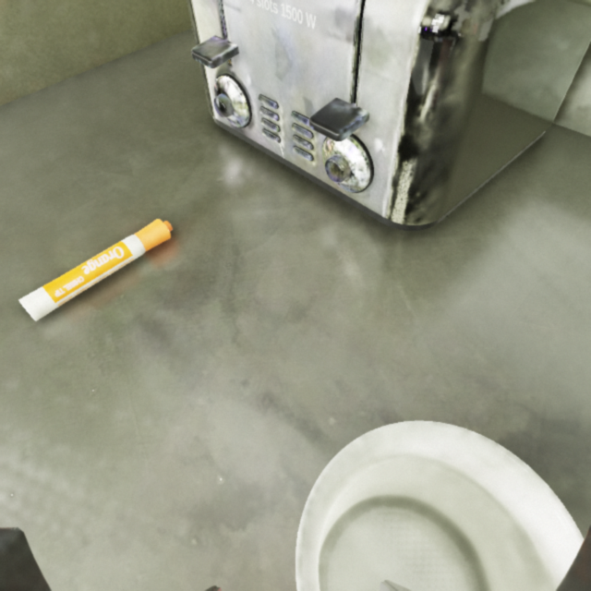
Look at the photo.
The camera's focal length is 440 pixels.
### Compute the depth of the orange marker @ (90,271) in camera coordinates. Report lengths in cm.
32 centimetres.

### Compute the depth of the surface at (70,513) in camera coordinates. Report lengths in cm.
23 centimetres.

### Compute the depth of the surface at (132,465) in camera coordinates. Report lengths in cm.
25 centimetres.

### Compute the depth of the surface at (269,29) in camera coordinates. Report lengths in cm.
32 centimetres.

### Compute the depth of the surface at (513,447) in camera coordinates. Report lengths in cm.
25 centimetres.

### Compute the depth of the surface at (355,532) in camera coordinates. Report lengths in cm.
22 centimetres.

